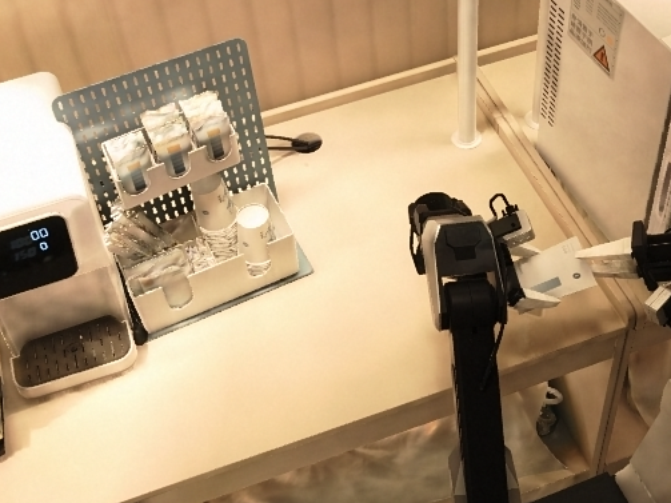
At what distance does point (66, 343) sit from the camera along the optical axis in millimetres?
1650

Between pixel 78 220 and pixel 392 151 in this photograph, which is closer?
pixel 78 220

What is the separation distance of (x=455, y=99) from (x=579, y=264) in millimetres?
590

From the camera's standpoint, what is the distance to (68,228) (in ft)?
4.714

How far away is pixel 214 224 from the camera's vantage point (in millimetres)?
1657

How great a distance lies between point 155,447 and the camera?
1548mm

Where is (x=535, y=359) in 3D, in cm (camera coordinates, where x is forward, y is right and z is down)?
(159.4, 31.1, 16.8)

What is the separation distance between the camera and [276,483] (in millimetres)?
1866

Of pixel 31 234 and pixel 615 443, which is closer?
pixel 31 234

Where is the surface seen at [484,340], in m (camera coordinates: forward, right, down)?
(1.206, 0.176, 0.105)

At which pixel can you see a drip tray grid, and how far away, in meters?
(119,328), 1.660 meters

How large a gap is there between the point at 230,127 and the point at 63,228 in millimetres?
280

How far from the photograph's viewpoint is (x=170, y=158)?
1491mm

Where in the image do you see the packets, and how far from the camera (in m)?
[214,144], 1.512 m

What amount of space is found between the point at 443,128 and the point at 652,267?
62.2 centimetres

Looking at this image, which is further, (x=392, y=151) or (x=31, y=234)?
(x=392, y=151)

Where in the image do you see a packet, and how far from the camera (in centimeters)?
(134, 167), 147.0 centimeters

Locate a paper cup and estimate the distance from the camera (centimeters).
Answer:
(256, 223), 163.7 centimeters

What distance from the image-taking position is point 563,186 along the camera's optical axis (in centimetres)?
182.1

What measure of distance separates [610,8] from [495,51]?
599 mm

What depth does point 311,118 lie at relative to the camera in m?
1.988

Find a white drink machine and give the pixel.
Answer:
(10, 130)
